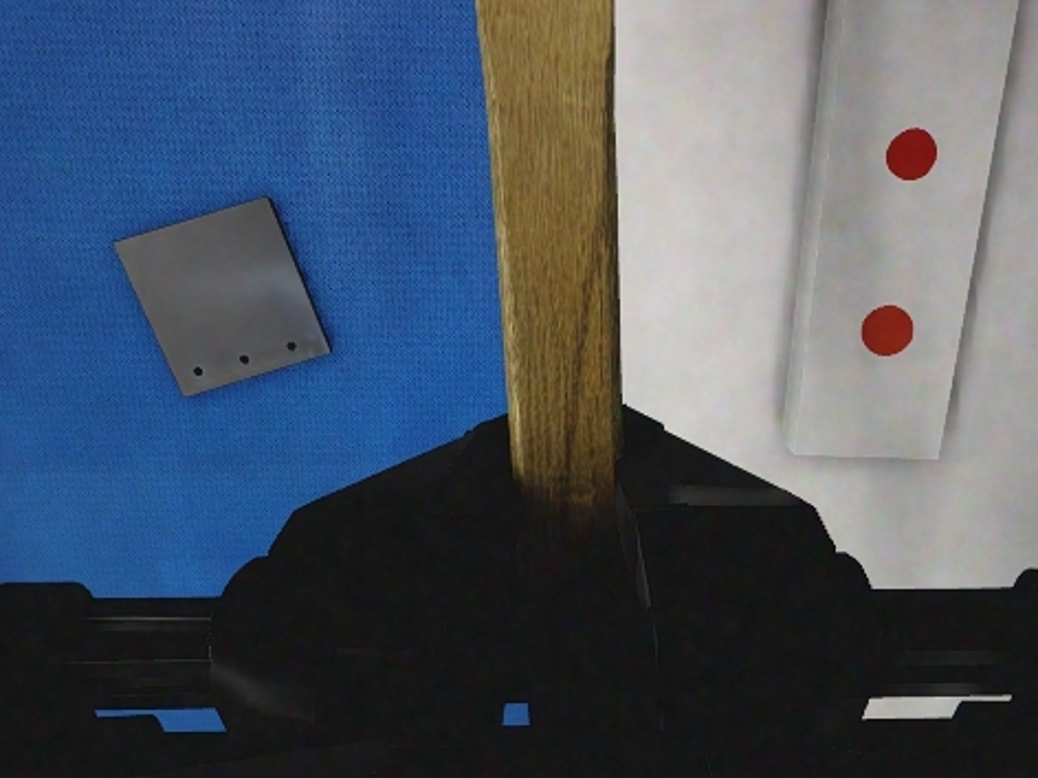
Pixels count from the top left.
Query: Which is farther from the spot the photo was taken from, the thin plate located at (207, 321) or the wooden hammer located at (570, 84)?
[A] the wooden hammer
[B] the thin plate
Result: B
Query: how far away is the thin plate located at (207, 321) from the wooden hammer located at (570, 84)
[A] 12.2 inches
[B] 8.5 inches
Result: B
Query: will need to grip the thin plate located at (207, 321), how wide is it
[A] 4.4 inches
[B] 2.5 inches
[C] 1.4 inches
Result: B
